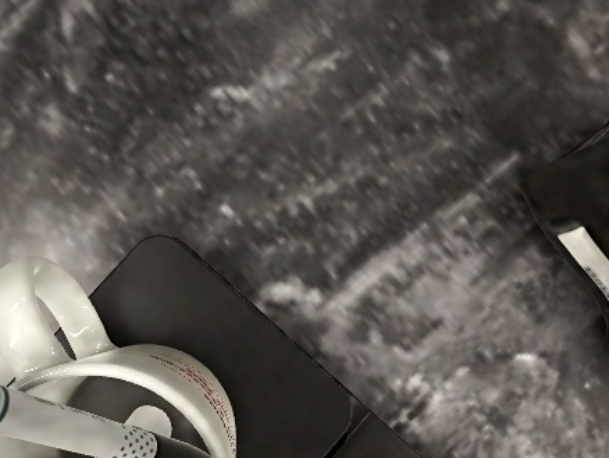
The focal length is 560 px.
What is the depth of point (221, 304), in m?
0.252
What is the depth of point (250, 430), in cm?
24.9
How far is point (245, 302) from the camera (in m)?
0.252
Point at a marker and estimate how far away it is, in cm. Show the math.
Pixel: (52, 416)
Opposite edges: (30, 441), (40, 398)
Span in the image = √((40 - 30)² + (441 - 398)²) = 44 px
Actual span ≈ 1.2 cm
Distance = focal length · actual span / span in the image = 560 · 1.2 / 44 = 15.3 cm
